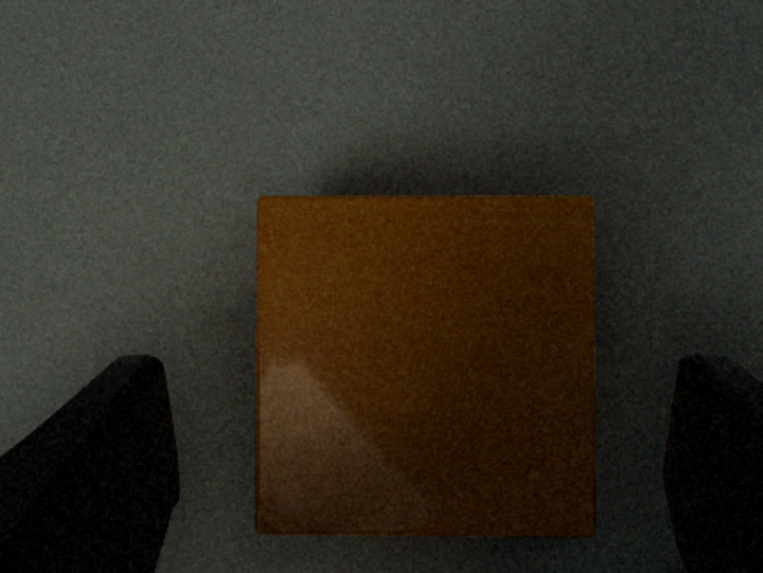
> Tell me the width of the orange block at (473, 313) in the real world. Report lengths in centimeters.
3.9
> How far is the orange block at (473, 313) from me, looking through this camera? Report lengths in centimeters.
11.2
